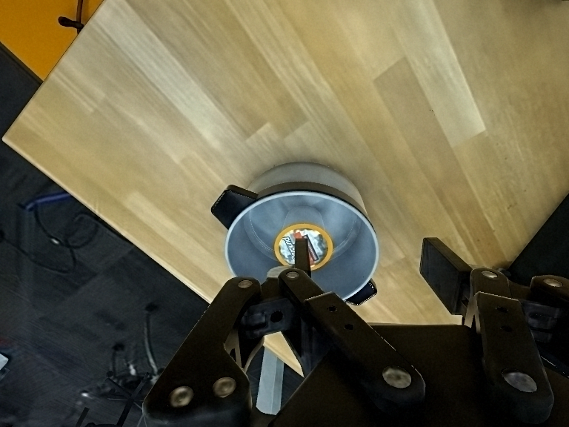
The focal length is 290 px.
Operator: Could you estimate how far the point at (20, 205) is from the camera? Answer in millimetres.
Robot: 1243 millimetres.
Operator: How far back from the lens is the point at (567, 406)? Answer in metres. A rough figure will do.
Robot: 0.06 metres.
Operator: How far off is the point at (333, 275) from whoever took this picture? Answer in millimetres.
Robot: 285 millimetres.
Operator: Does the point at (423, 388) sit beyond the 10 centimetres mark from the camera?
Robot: No.
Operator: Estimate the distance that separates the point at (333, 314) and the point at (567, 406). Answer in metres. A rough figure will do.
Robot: 0.05 metres.
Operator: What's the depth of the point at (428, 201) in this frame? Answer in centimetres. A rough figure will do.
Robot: 27 centimetres.
